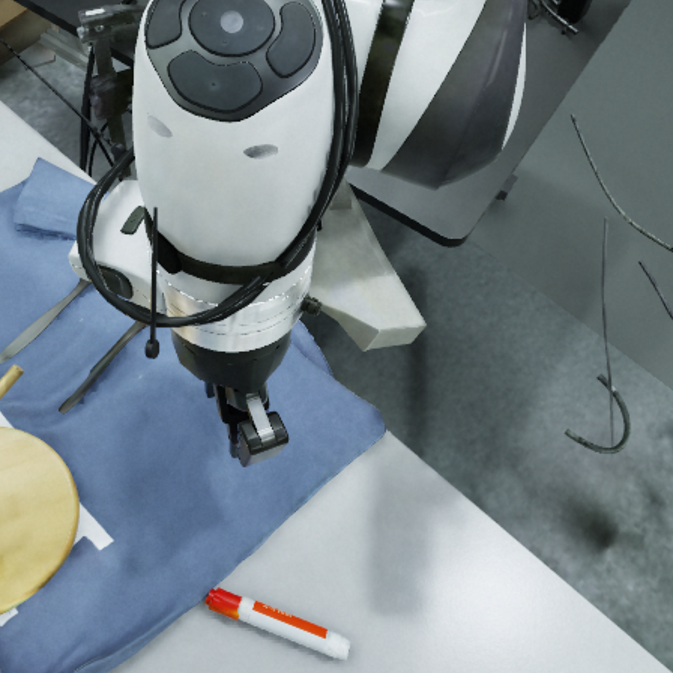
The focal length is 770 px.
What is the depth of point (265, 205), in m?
0.325
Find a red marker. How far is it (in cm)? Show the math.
Location: (280, 627)
Opposite edges: (239, 606), (348, 650)
Size in pixels = sqrt((348 - 239)^2 + (650 - 606)^2) = 118 px
Actual size ≈ 9.3 cm
Depth = focal length * actual size / size in pixels = 770 * 9.3 / 118 = 60.7 cm
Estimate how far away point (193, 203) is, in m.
0.323
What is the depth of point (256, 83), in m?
0.287
